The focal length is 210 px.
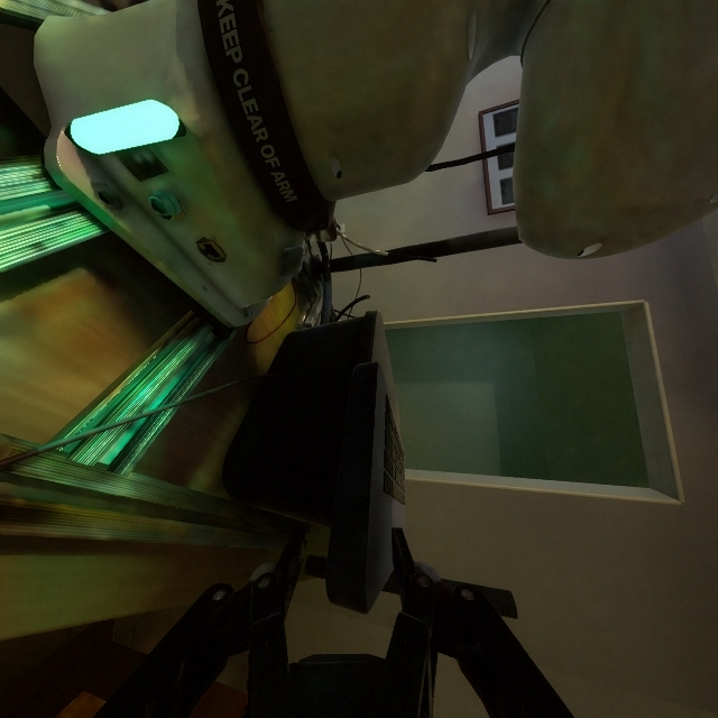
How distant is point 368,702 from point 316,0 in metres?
0.273

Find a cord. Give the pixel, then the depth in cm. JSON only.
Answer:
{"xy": [328, 274], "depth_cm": 42.6}

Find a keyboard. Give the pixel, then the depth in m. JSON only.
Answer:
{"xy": [365, 454], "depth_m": 0.147}

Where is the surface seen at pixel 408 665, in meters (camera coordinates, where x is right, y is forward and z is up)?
(0.016, 0.067, -0.097)

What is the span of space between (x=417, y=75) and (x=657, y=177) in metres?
0.127

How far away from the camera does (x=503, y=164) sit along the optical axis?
3.864 feet

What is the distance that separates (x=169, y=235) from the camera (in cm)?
17.5

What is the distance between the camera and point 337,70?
4.25 inches

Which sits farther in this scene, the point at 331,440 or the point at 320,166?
the point at 331,440

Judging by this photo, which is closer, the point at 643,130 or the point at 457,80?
the point at 643,130

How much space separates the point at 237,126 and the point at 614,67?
189 millimetres

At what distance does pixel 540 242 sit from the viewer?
0.151 meters

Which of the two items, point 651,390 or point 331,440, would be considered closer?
point 331,440

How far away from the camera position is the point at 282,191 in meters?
0.151

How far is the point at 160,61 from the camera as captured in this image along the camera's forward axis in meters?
0.114

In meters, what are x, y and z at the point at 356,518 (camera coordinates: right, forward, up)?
(-0.002, 0.127, -0.096)

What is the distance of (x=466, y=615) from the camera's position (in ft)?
0.288

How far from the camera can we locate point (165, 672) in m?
0.069

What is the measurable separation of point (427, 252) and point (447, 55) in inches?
13.15
